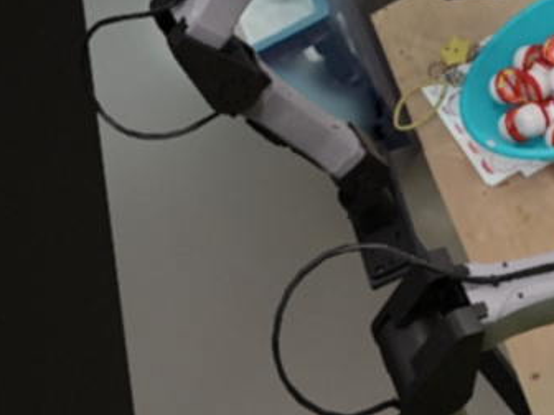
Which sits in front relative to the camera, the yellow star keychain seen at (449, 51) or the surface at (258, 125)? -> surface at (258, 125)
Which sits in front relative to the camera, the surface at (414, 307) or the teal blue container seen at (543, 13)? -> surface at (414, 307)
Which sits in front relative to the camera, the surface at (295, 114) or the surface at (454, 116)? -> surface at (295, 114)
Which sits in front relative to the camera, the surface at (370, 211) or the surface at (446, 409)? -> surface at (446, 409)
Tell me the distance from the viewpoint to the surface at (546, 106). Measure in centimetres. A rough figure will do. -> 140
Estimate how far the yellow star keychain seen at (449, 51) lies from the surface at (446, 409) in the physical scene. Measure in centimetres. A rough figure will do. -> 80
